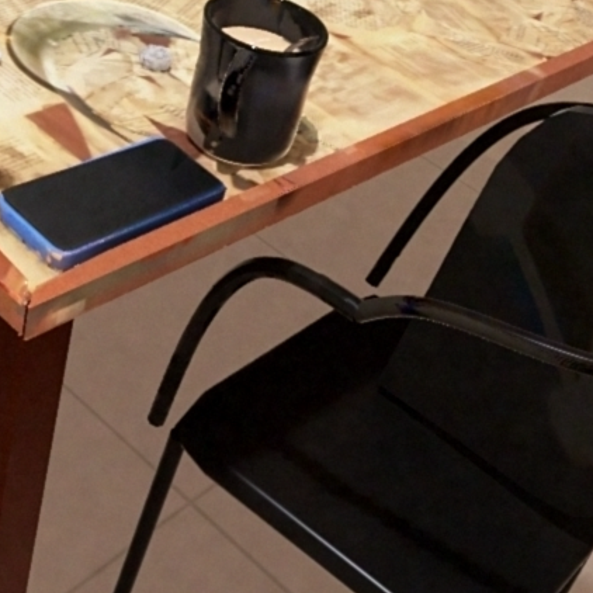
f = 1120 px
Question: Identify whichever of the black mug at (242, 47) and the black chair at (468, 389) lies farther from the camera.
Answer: the black chair

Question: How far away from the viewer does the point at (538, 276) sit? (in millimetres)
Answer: approximately 918 millimeters

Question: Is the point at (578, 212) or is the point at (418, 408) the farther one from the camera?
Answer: the point at (418, 408)

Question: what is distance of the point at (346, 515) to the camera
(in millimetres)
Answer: approximately 950 millimeters

